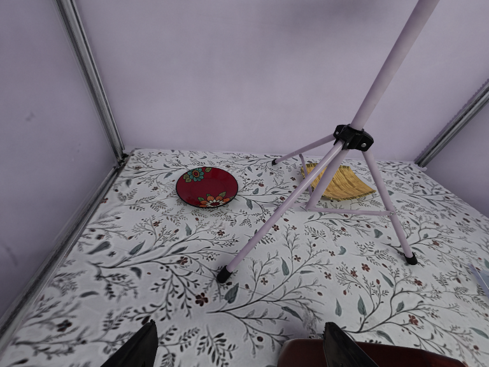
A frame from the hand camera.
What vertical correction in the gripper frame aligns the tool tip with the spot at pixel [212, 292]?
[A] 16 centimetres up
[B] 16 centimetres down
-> B
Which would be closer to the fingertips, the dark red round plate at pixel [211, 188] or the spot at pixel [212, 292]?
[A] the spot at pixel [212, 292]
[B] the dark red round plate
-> A
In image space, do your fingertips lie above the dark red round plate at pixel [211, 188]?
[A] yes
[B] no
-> B
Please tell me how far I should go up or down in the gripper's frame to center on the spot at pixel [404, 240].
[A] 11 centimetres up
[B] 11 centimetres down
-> B
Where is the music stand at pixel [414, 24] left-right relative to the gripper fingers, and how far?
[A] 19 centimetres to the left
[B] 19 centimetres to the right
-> B
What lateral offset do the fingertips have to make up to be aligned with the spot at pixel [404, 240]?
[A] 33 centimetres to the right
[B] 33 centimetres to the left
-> A
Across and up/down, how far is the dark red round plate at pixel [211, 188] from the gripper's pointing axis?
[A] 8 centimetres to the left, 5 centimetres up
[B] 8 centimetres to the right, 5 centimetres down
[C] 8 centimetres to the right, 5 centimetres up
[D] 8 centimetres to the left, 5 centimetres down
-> D
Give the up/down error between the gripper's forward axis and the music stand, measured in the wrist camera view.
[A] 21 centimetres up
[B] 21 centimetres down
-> A
